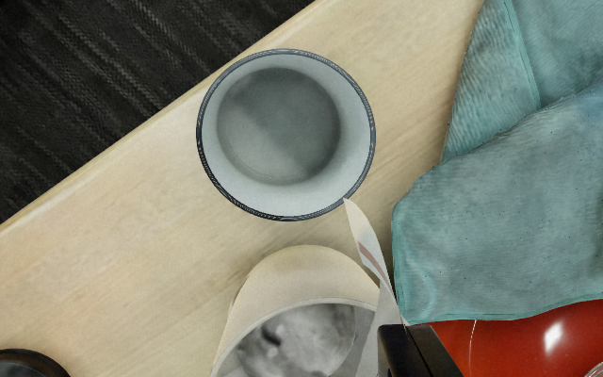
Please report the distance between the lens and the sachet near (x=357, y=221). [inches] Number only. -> 7.7
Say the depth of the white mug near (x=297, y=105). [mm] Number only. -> 358
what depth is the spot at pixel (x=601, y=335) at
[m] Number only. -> 0.391
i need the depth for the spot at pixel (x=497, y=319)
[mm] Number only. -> 357
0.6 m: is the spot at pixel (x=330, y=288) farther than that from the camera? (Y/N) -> N.
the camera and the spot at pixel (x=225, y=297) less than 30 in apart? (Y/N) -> Y.
